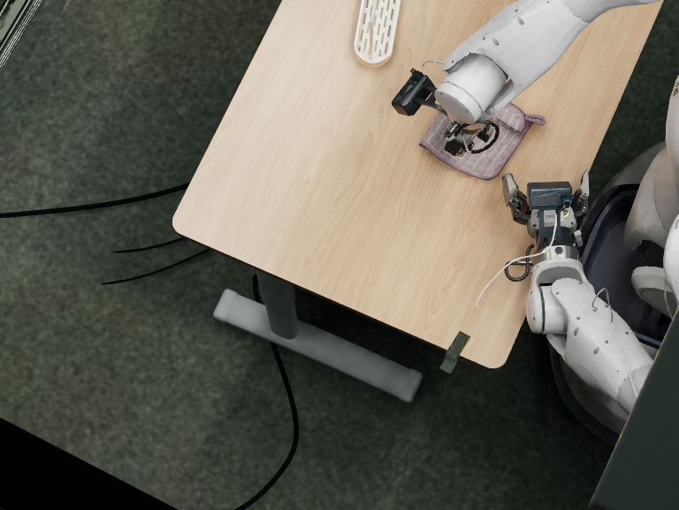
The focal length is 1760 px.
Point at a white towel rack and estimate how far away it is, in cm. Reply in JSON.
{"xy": [368, 34], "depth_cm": 298.3}
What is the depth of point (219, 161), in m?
2.93
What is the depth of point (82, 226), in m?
3.58
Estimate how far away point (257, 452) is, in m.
3.43
